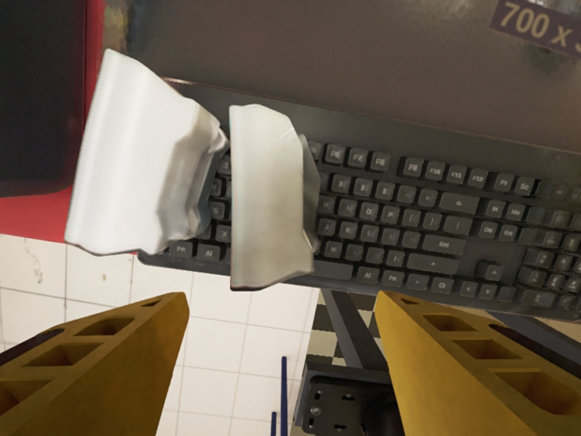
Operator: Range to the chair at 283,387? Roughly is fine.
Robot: Maybe 96cm.
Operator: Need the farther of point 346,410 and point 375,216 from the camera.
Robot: Point 346,410 is further away.
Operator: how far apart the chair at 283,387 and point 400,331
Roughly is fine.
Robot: Best guess: 115cm.
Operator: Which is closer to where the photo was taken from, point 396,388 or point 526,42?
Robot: Point 396,388 is closest.
